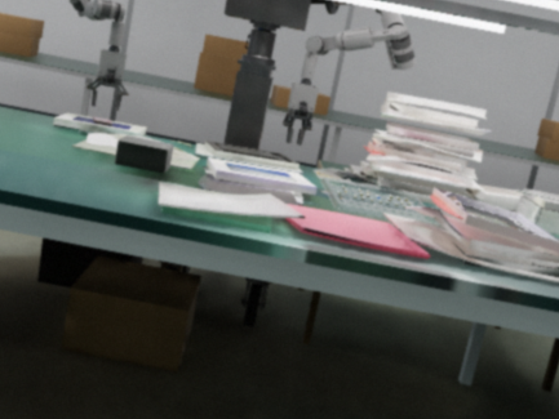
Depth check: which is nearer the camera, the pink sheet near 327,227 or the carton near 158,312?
The pink sheet.
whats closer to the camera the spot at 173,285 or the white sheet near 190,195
The white sheet near 190,195.
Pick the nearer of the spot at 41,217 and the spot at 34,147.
The spot at 41,217.
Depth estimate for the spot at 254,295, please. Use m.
2.99 m.
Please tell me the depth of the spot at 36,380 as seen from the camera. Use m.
2.30 m.
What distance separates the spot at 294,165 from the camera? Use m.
2.68 m.
